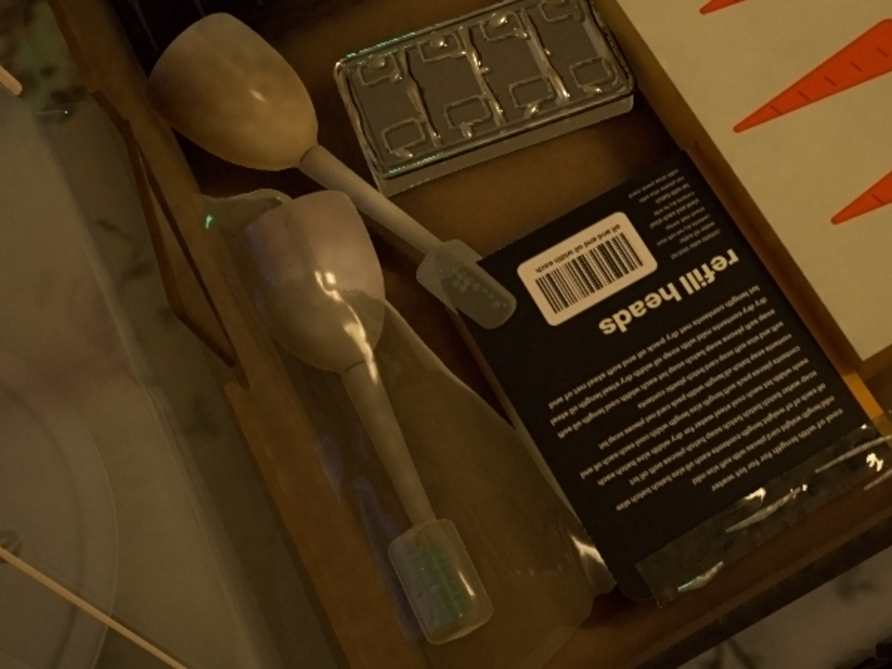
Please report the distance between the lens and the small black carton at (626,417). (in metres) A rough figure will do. 0.42
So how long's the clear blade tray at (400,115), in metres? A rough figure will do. 0.08
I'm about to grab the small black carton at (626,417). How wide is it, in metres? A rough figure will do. 0.08
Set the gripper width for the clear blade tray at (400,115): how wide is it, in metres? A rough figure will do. 0.04
